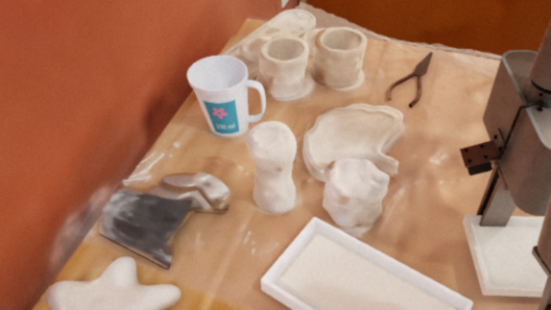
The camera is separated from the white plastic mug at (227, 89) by 71 cm.
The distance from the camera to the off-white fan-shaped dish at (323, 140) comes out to 75 cm.
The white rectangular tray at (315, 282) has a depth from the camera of 58 cm.
